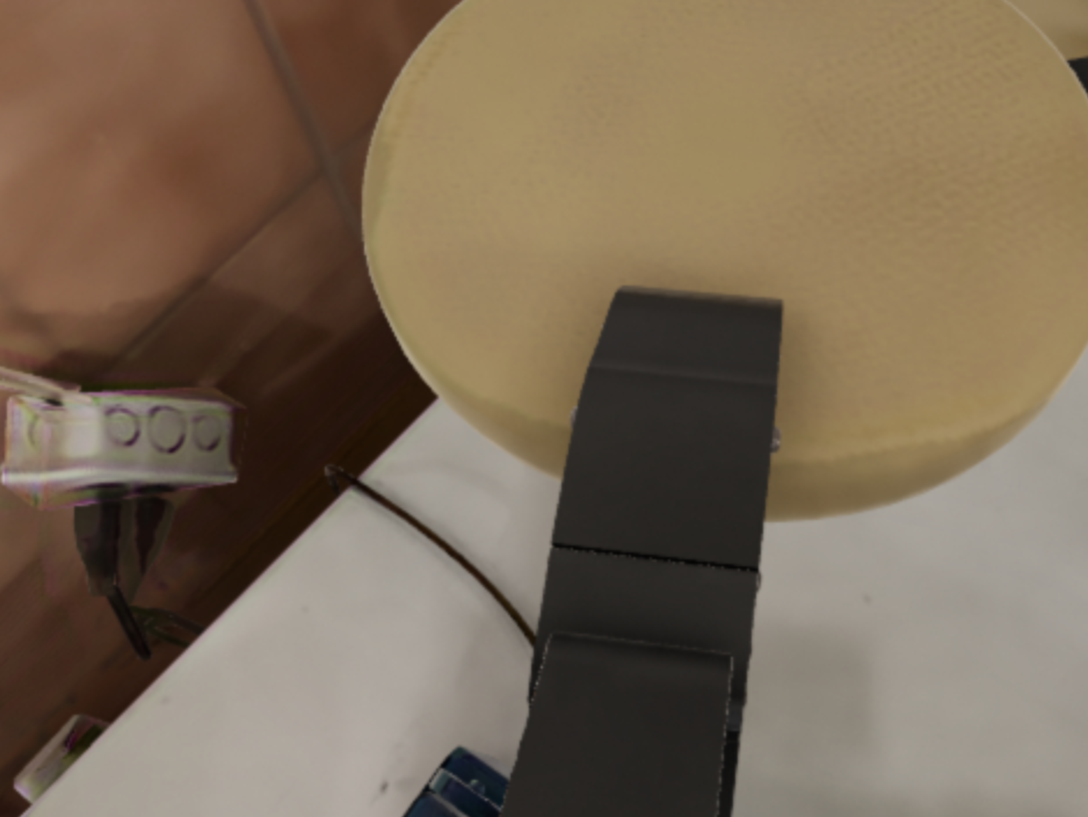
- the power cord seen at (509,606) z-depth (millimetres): 436
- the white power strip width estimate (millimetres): 59
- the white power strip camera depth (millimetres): 506
